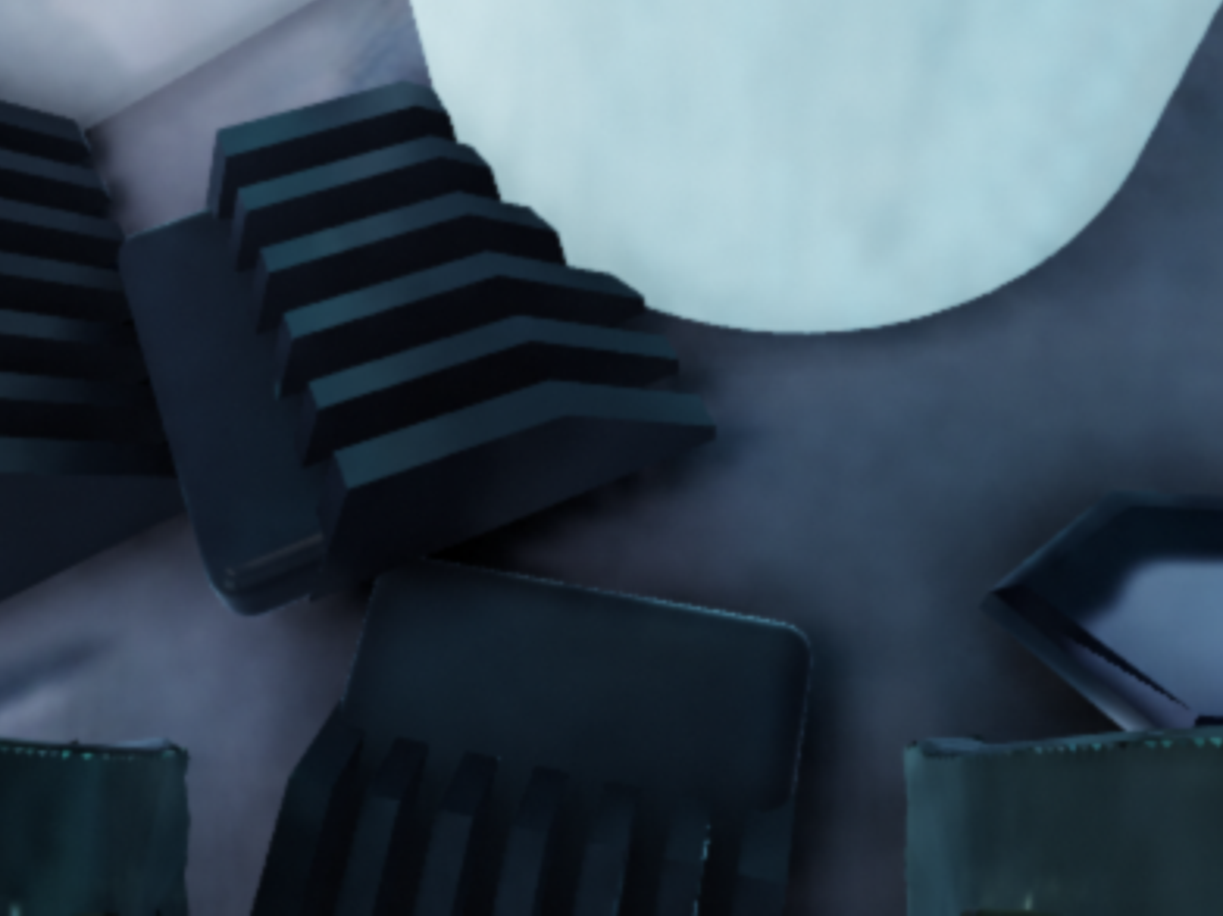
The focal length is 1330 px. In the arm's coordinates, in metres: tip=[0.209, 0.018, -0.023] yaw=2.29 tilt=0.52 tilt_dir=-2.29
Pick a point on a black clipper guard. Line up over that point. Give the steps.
Black clipper guard: pixel (317, 464)
Where the gripper would land: (556, 855)
Gap right in the image: about -0.017 m
Gap up in the image: about 0.027 m
Image right, in the arm's axes = (cos(yaw), sin(yaw)) = (cos(2.29), sin(2.29)) = (-0.659, 0.752)
Image up, in the arm's axes = (-sin(yaw), cos(yaw)) = (-0.752, -0.659)
Move = gap right * image right + gap up * image up = -0.017 * (-0.659, 0.752) + 0.027 * (-0.752, -0.659) = (-0.009, -0.031) m
Goal = tip + move = (0.209, 0.018) + (-0.009, -0.031) = (0.200, -0.013) m
Distance to move = sqrt((-0.009)^2 + (-0.031)^2) = 0.032 m
Already lined up (within 0.02 m)? 0.032 >= 0.02, so no
